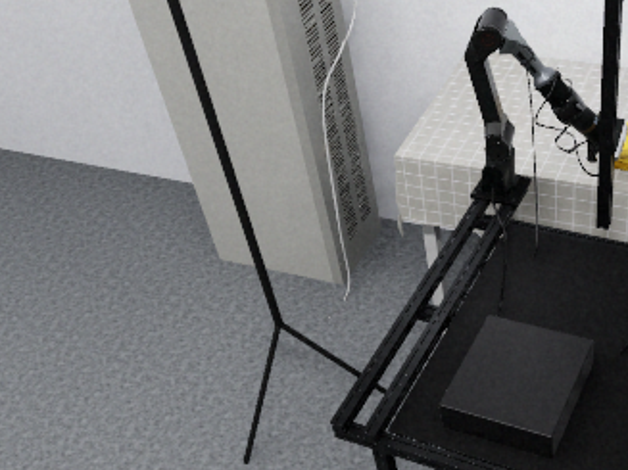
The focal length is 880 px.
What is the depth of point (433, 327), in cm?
191.0
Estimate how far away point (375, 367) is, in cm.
183.7
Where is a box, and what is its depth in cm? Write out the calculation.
Location: (540, 382)
Endpoints: (460, 366), (575, 400)
Size in the image = √((575 - 460)² + (400 - 366)²) = 120 px
Real size ≈ 23.7 cm
Depth = focal length · real size / size in the image = 880 · 23.7 / 120 = 173.8 cm
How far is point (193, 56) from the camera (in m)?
1.932
